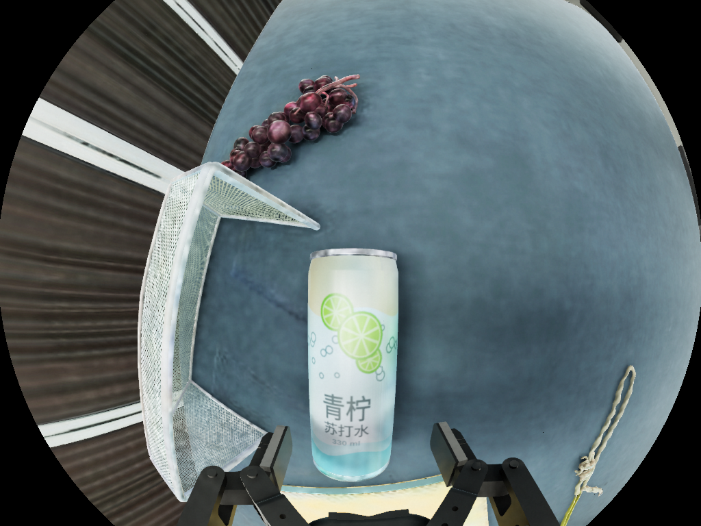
| the surface at 455,116 range from camera | 17.4 centimeters |
| sideways move to the surface at 455,116 | 8.6 centimeters right |
| range to the surface at 261,401 from gripper tips | 10.9 centimeters |
| side offset from the fingertips to the surface at 296,401 | 5.3 centimeters left |
| wrist cam up-down from the gripper axis to the surface at 455,116 | 23.1 centimeters up |
